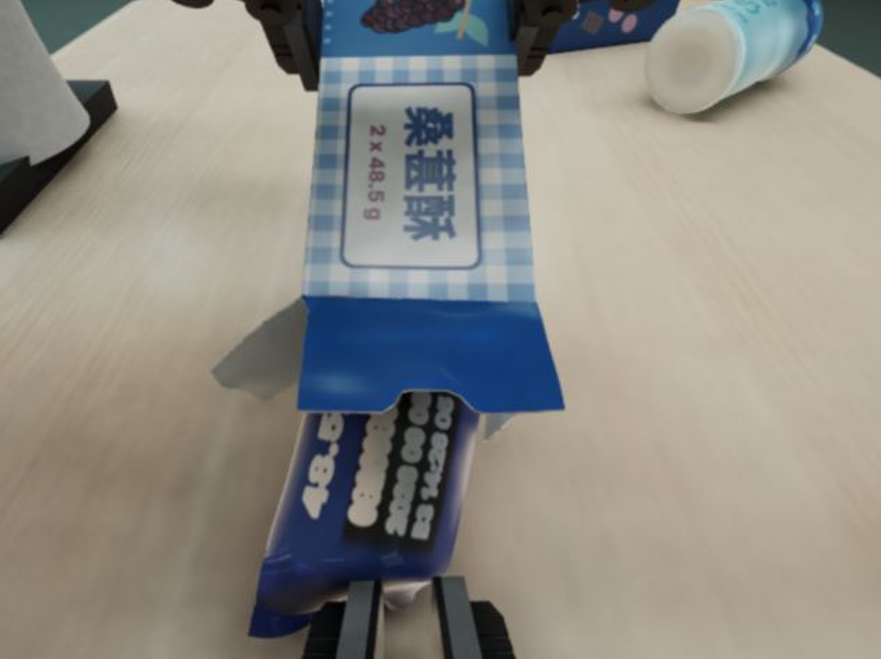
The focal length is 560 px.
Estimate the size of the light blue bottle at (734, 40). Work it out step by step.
Real size ≈ 14.1 cm
Opposite edges: (645, 82), (819, 1)
Size in the image = √((819 - 645)² + (82 - 1)²) = 192 px
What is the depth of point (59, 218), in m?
0.289
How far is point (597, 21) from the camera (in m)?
0.498
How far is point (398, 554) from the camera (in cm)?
11.9
